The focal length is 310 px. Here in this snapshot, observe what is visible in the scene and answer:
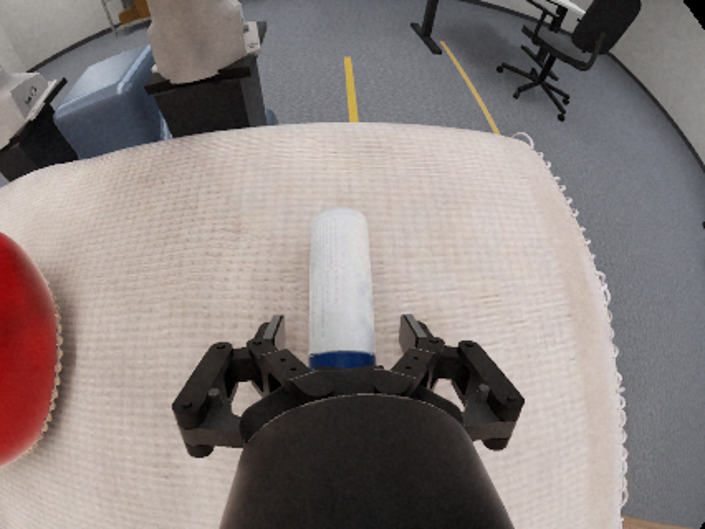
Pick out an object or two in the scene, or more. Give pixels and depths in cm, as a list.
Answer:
- red drum (4, 346): 10.8 cm

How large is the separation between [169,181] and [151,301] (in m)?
0.13

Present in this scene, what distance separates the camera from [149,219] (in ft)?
0.84

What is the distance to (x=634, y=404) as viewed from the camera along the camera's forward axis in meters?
0.90

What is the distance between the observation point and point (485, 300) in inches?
9.71

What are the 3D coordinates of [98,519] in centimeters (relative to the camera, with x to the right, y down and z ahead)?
(-21.0, 21.6, 12.9)

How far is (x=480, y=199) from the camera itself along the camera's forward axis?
294 millimetres

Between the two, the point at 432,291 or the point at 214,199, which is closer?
the point at 432,291

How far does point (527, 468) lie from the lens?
0.19m

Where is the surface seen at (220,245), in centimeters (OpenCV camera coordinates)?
(-11.2, -1.7, 24.8)

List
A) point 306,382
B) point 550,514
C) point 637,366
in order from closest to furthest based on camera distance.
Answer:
point 306,382
point 550,514
point 637,366

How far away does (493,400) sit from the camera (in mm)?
107

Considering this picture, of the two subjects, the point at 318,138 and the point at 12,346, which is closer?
the point at 12,346

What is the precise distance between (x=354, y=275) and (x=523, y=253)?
7.14 inches

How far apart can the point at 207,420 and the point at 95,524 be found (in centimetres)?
23.1

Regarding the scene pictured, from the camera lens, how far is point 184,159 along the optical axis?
289 mm

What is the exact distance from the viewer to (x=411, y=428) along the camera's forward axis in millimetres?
60

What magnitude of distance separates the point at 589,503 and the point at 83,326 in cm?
50.5
